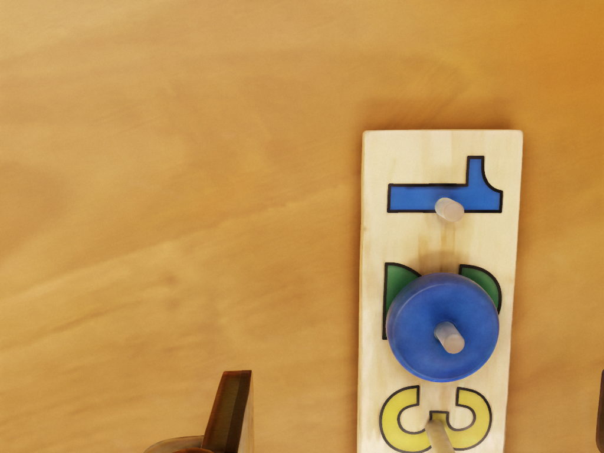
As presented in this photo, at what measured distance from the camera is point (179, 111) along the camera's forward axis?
217 millimetres

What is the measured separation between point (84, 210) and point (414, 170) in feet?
0.381

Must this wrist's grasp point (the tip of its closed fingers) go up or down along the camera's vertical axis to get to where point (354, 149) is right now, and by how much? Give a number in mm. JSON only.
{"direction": "up", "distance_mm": 69}

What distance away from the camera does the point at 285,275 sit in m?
0.230

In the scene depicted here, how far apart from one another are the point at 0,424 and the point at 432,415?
0.161 m

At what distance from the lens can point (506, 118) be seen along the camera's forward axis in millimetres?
221

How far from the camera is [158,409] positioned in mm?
238

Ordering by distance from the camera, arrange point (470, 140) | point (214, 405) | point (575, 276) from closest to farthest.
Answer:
point (214, 405), point (470, 140), point (575, 276)

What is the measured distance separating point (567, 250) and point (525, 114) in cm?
5.3

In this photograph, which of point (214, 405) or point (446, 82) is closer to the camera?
point (214, 405)

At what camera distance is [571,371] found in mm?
240

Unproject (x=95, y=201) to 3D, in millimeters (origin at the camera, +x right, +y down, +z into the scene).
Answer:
(-73, -9, 222)

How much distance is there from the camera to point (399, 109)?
0.719 feet

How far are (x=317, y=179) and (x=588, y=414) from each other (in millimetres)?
140

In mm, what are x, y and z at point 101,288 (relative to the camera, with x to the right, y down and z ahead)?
(-73, 23, 228)

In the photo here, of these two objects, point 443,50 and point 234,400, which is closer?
point 234,400

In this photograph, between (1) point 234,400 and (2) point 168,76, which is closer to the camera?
(1) point 234,400

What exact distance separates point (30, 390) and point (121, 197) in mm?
82

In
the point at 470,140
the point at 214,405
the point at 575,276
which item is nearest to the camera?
the point at 214,405

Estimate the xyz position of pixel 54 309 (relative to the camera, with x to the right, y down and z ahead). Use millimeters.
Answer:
(-90, 30, 229)

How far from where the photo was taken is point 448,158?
21.1cm

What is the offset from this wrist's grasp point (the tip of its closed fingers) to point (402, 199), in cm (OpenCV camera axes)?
(0.4, -5.1, 4.8)

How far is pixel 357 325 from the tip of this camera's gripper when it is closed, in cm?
6.9

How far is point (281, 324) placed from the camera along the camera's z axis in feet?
0.765

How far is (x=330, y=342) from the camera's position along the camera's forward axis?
0.771ft

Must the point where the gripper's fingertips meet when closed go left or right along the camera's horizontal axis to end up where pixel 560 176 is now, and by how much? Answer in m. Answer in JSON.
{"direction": "right", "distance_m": 0.062}
